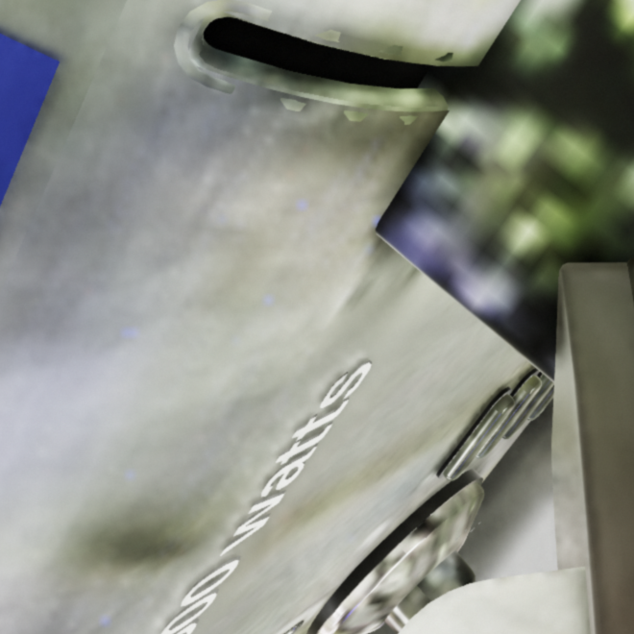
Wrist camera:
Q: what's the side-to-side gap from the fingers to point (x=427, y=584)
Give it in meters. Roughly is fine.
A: 0.02 meters left to line up with point (x=427, y=584).
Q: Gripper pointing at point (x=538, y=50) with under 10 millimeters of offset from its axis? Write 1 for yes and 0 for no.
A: 0
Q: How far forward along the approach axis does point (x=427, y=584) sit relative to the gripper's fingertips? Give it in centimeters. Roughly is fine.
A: Around 8 centimeters forward.
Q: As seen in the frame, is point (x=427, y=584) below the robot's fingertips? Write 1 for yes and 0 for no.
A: 1.
